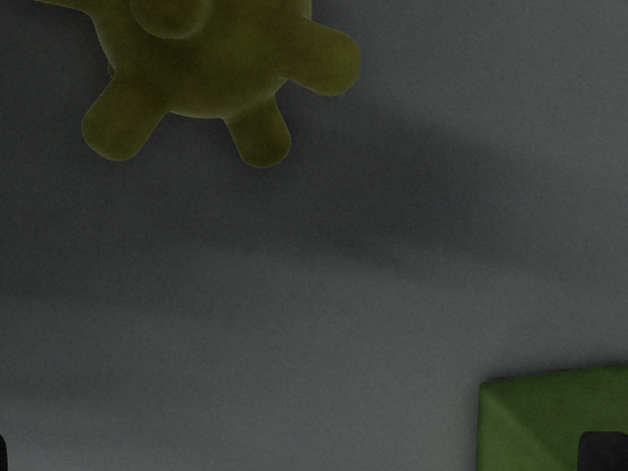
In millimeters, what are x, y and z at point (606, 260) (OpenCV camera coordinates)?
(95, 8, 245)

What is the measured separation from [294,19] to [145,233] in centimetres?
8.3

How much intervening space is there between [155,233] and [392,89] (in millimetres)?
78

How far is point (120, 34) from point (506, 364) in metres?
0.16

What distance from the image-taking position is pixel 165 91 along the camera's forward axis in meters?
0.15

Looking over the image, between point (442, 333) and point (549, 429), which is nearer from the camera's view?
point (549, 429)

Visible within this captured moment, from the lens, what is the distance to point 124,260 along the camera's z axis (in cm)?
20.8

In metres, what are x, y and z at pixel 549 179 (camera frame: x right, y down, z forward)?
(0.073, -0.017, 0.233)

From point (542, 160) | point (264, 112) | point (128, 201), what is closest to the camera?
point (264, 112)

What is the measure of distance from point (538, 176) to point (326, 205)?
0.07 m

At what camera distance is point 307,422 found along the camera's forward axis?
0.770 feet

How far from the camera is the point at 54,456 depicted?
0.22m

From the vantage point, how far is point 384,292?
229 mm

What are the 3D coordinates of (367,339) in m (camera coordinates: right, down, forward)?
(0.017, 0.032, 0.232)

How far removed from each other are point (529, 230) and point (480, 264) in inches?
0.75

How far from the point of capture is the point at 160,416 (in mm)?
223

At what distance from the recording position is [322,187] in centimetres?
21.6

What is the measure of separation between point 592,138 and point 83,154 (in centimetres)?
15.1

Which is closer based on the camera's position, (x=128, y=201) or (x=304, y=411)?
(x=128, y=201)

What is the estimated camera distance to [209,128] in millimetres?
204

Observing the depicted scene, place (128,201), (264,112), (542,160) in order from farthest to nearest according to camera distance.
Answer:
(542,160)
(128,201)
(264,112)

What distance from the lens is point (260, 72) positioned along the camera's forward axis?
0.505 ft
